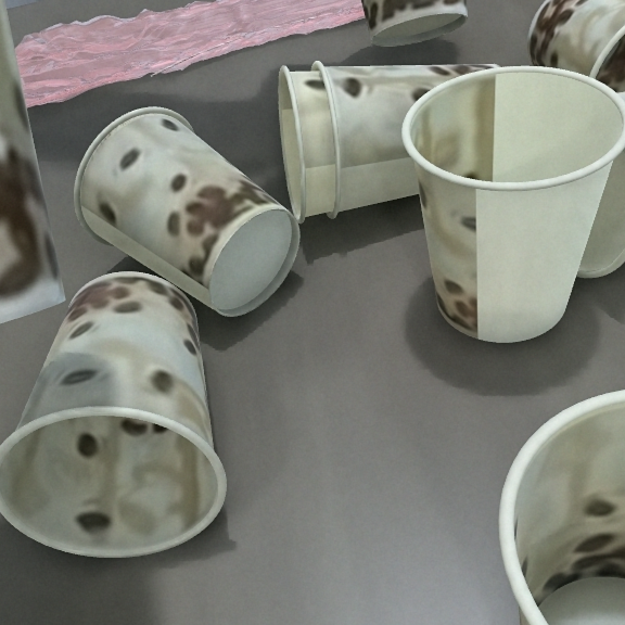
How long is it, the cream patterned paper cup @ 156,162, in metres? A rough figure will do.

about 0.11 metres

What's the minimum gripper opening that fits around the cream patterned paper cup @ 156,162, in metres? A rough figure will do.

about 0.06 metres

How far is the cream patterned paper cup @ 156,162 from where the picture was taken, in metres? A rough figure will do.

about 0.32 metres

